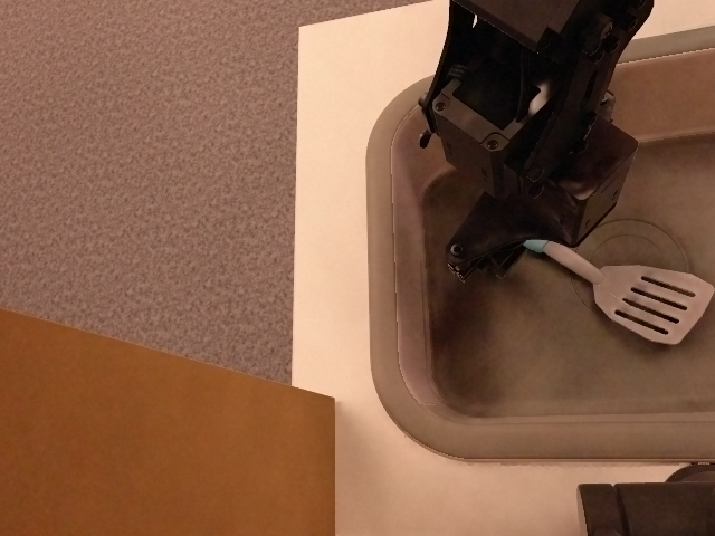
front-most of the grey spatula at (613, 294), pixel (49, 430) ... pixel (49, 430)
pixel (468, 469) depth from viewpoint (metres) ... 0.222
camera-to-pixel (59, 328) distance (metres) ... 0.101
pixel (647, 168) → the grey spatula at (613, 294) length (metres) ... 0.075
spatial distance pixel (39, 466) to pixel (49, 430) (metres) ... 0.006
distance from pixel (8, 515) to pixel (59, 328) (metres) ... 0.030
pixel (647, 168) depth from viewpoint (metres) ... 0.298
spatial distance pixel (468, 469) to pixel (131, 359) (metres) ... 0.150
